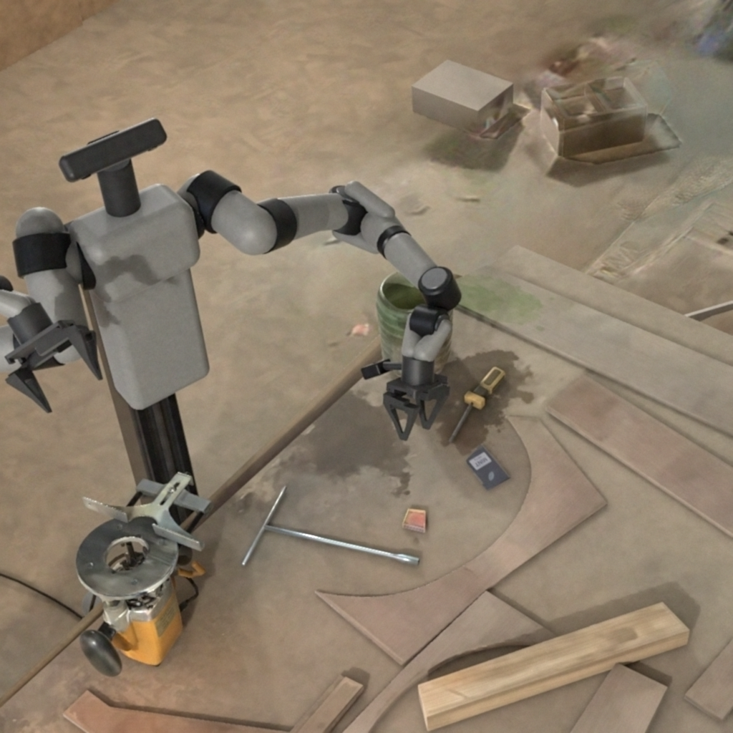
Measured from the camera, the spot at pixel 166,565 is 2.02 m away.
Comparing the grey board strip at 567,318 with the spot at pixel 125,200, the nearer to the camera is the spot at pixel 125,200.
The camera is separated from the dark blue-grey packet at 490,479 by 2.44 m.
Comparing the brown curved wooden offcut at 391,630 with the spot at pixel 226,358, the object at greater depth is the spot at pixel 226,358.
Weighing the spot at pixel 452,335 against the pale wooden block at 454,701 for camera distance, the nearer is the pale wooden block at 454,701.
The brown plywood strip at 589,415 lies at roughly 2.53 m from the camera.
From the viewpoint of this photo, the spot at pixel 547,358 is 2.67 m away.
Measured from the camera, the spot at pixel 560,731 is 2.05 m away.
